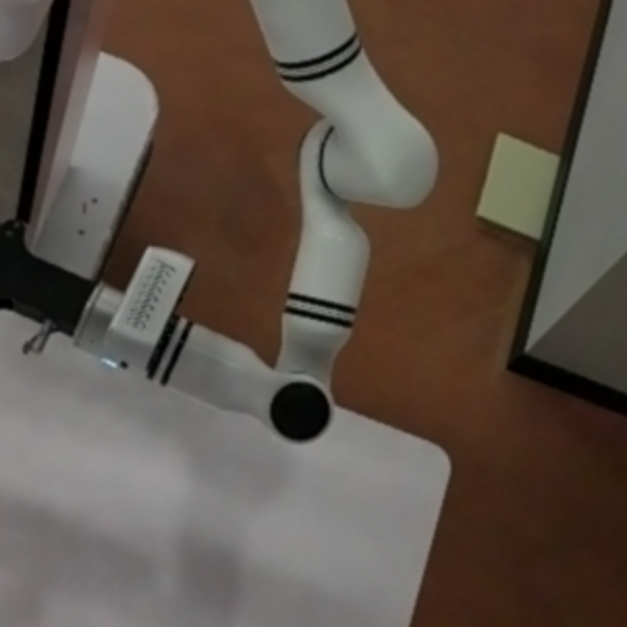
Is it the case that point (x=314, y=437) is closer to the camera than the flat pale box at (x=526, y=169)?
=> yes
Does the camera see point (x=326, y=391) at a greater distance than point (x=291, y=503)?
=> no
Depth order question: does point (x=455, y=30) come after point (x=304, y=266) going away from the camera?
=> yes
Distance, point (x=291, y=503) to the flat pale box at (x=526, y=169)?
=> 1.28 m
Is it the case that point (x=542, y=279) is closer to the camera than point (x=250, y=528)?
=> no
